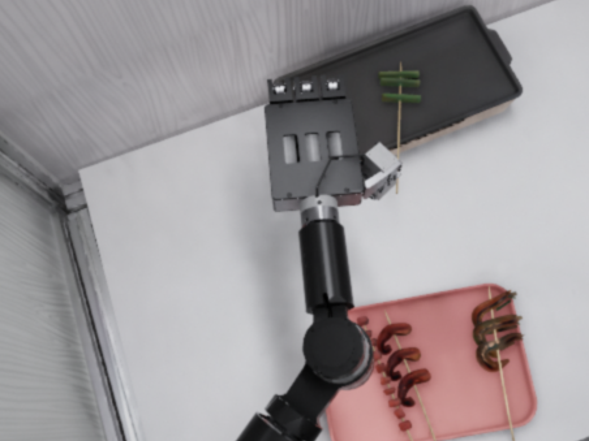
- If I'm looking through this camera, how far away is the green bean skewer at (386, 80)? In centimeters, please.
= 98.0
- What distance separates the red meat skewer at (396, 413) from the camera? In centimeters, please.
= 86.4
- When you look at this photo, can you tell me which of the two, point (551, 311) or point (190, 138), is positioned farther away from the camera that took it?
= point (190, 138)
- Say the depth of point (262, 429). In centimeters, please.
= 59.6
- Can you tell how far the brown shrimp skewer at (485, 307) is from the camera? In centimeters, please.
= 90.1
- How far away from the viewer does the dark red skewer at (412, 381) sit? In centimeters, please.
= 87.4
